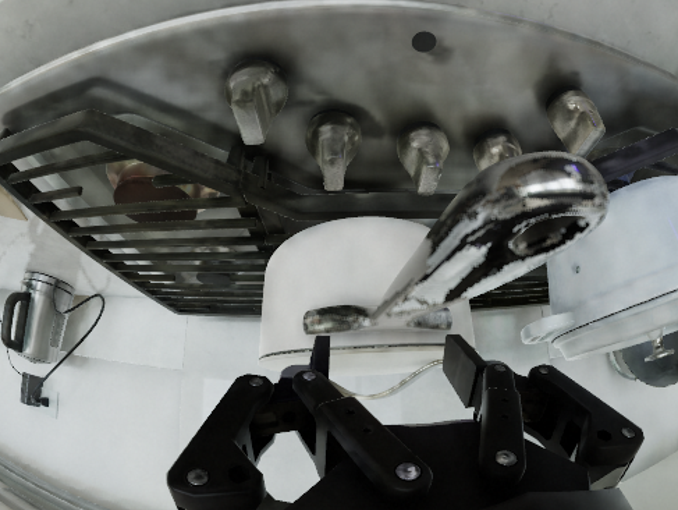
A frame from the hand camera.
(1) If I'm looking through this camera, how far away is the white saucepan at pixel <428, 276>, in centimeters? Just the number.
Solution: 7.1
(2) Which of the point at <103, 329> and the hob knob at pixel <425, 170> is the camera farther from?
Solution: point at <103, 329>
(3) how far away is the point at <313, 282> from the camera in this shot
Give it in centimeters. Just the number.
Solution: 24.0
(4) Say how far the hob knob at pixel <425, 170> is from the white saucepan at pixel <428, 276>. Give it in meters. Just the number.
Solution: 0.164
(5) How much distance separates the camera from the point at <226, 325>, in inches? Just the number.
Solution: 25.1
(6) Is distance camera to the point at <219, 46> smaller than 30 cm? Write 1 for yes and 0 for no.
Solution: 1
